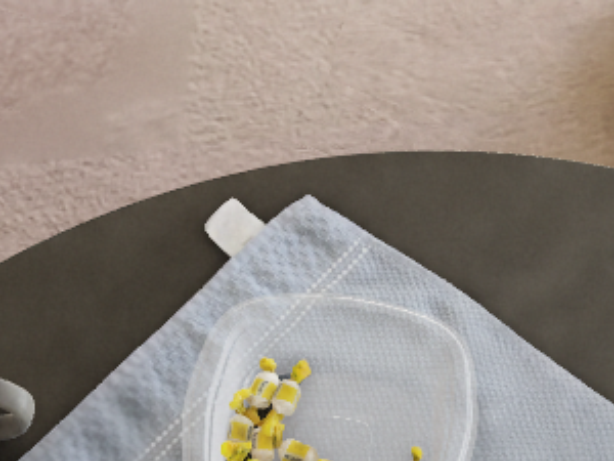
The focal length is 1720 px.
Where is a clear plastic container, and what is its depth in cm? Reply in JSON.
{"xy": [361, 418], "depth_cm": 111.2}
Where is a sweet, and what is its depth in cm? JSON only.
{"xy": [293, 449], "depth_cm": 108.5}
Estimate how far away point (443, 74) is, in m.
2.213
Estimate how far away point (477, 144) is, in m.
2.156
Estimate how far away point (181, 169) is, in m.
2.144
